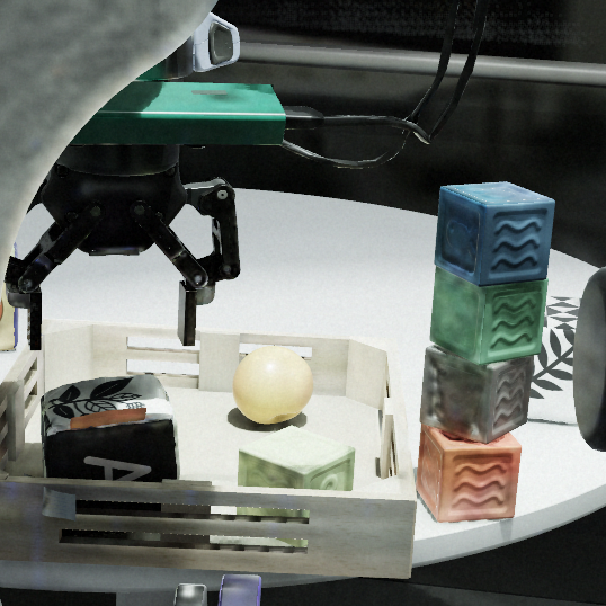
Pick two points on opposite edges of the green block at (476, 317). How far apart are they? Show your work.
Physical size: about 7.3 cm
Edges: (431, 313), (543, 325)
Apparent size = sqrt((543 - 431)^2 + (325 - 313)^2) = 113 px
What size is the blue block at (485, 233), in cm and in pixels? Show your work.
Physical size: about 7.2 cm
Edges: (437, 229), (550, 239)
Apparent size = sqrt((550 - 437)^2 + (239 - 229)^2) = 113 px
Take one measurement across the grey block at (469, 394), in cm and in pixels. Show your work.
Physical size: about 7.3 cm
Edges: (422, 389), (529, 402)
Apparent size = sqrt((529 - 422)^2 + (402 - 389)^2) = 108 px
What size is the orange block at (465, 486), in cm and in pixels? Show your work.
Physical size: about 5.4 cm
Edges: (462, 521), (470, 440)
Apparent size = sqrt((470 - 462)^2 + (521 - 440)^2) = 81 px
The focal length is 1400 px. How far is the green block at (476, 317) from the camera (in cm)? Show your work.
Depth = focal length * physical size / apparent size = 1400 * 7.3 / 113 = 90.4 cm
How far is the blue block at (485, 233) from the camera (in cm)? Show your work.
Depth = focal length * physical size / apparent size = 1400 * 7.2 / 113 = 89.2 cm
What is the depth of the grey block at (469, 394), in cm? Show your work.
Depth = focal length * physical size / apparent size = 1400 * 7.3 / 108 = 94.6 cm
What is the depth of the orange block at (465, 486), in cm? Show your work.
Depth = focal length * physical size / apparent size = 1400 * 5.4 / 81 = 93.3 cm
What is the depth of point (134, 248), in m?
0.82
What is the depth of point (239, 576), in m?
0.68
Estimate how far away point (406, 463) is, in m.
0.88
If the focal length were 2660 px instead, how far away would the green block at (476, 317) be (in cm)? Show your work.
Depth = focal length * physical size / apparent size = 2660 * 7.3 / 113 = 171.8 cm
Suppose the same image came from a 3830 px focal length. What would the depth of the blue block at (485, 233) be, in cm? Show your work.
Depth = focal length * physical size / apparent size = 3830 * 7.2 / 113 = 244.0 cm
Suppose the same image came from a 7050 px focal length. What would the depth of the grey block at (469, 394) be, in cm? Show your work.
Depth = focal length * physical size / apparent size = 7050 * 7.3 / 108 = 476.5 cm
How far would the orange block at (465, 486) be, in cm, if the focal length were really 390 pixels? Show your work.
Depth = focal length * physical size / apparent size = 390 * 5.4 / 81 = 26.0 cm
